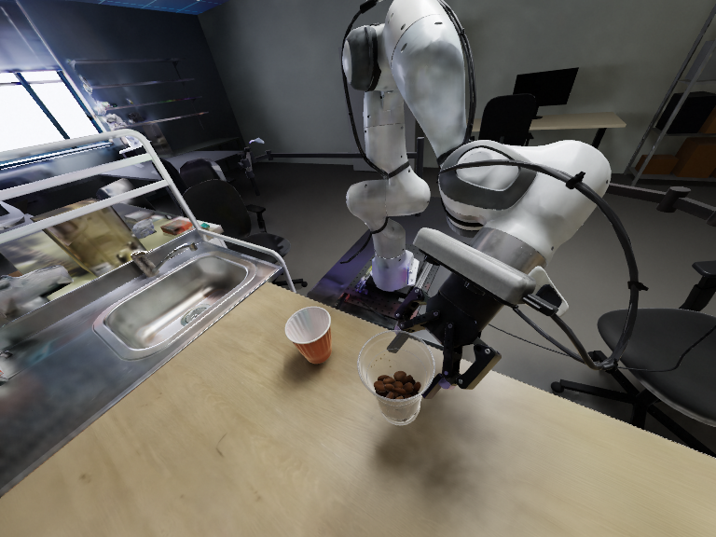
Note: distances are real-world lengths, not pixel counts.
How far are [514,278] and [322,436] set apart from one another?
435mm

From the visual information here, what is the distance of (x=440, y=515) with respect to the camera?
351 millimetres

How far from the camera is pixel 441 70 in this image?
36.4 centimetres

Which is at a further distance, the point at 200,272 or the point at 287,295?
the point at 200,272

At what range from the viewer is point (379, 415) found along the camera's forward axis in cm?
46.3

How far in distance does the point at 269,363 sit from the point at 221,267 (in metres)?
0.643

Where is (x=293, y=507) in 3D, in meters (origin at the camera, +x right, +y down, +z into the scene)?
(-0.101, 0.373, 0.376)

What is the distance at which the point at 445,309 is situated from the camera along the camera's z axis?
329 mm

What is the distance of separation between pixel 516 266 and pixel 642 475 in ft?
1.318

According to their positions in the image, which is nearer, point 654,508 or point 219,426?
point 654,508

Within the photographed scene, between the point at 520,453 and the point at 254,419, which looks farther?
the point at 254,419

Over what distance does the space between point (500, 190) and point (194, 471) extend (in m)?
0.658

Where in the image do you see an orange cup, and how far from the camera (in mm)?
(316, 343), 497 mm

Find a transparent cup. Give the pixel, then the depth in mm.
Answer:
(411, 348), 350 mm

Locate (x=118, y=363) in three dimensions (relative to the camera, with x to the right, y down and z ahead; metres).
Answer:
(-0.638, 0.253, 0.643)

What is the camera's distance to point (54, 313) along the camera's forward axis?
80.2 cm

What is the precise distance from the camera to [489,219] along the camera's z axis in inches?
12.07

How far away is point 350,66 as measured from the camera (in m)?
0.493

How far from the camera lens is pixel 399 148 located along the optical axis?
0.641 metres
